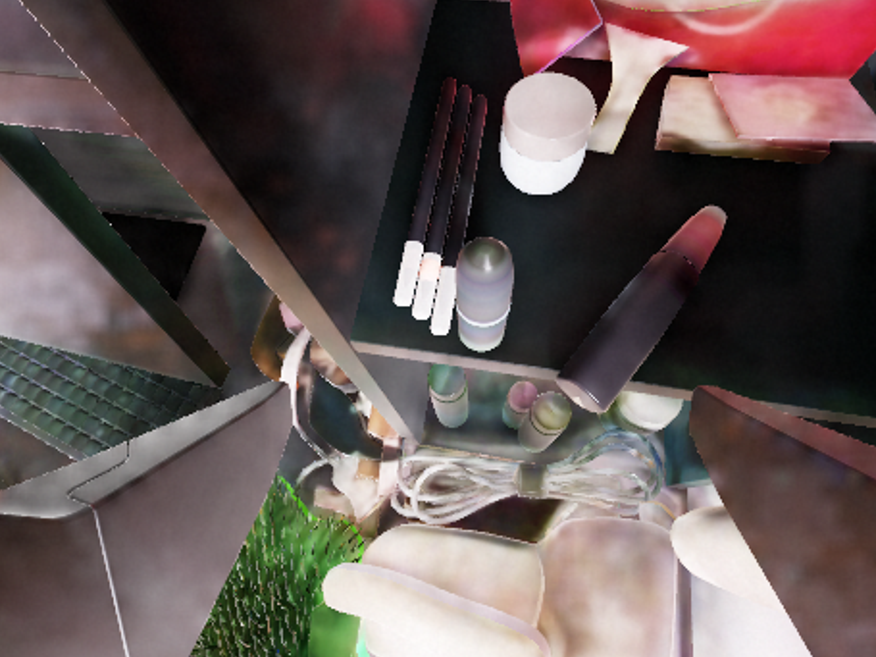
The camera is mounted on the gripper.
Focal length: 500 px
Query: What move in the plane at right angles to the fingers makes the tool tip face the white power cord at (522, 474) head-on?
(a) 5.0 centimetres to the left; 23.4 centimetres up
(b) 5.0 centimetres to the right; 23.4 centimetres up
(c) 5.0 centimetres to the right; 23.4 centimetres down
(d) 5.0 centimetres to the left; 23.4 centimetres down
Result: c
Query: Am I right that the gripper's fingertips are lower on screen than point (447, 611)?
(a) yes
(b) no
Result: b
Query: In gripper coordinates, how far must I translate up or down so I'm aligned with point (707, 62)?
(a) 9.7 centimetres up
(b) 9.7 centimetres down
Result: a
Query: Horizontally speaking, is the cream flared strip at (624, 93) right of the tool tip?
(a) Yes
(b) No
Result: a
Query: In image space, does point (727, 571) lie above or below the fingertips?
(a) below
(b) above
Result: a
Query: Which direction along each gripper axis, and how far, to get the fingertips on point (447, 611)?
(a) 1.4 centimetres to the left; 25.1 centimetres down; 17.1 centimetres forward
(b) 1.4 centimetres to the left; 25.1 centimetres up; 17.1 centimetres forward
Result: a
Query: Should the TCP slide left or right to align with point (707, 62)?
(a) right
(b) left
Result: a
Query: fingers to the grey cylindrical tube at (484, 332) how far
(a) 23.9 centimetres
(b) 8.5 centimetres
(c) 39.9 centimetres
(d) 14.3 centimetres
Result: b
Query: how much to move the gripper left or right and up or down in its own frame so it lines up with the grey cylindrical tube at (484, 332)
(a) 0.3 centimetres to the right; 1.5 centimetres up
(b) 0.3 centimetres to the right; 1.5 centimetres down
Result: b
